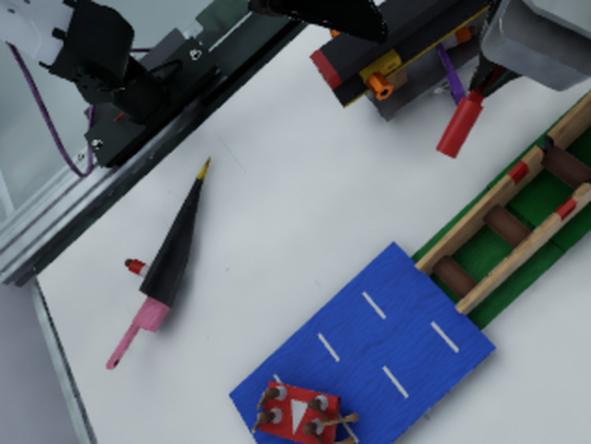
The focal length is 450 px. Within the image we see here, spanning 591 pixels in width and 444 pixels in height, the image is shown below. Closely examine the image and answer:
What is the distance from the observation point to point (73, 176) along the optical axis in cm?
65.1

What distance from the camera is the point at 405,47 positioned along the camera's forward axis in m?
0.419

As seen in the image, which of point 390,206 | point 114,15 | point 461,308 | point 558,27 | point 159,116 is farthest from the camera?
point 159,116

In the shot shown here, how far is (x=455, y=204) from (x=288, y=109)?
0.230 m

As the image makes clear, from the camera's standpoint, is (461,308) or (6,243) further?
(6,243)

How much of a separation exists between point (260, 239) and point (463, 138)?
0.823 feet

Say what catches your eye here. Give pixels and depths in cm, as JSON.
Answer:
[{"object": "red rod", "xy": [474, 107], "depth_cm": 31.2}, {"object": "brown cylinder", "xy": [580, 172], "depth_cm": 34.6}, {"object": "long channel", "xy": [446, 28], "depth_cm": 41.5}]

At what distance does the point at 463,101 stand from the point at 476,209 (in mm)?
98

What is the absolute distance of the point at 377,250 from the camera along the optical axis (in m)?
0.440

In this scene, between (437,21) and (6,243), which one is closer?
(437,21)

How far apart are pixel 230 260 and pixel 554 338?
0.322 metres

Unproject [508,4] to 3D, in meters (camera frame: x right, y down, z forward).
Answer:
(0.077, -0.079, 0.157)

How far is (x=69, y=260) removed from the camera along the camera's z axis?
23.85 inches

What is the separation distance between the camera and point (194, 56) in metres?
0.591

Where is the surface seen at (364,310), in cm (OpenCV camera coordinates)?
(6.3, 7.9, 40.9)

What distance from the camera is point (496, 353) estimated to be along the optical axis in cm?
37.1

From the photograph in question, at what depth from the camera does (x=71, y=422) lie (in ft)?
1.878

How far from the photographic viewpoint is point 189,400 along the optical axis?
18.72 inches
